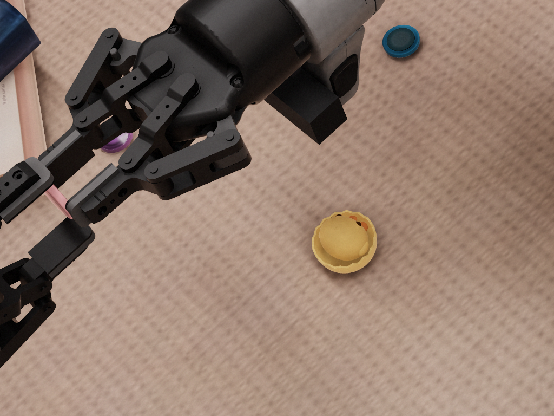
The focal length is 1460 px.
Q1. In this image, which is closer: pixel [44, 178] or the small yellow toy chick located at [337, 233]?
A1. Pixel [44, 178].

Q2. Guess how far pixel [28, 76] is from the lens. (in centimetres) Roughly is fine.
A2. Approx. 118 centimetres.

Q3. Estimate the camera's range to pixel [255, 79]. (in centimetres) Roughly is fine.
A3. Approx. 86 centimetres.

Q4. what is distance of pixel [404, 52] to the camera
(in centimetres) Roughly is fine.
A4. Approx. 112 centimetres.

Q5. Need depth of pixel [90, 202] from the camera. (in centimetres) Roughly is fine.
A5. Approx. 84 centimetres.

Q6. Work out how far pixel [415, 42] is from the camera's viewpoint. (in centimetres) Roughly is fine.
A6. Approx. 112 centimetres.

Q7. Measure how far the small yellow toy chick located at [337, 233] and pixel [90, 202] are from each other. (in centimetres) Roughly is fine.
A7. Approx. 23 centimetres.

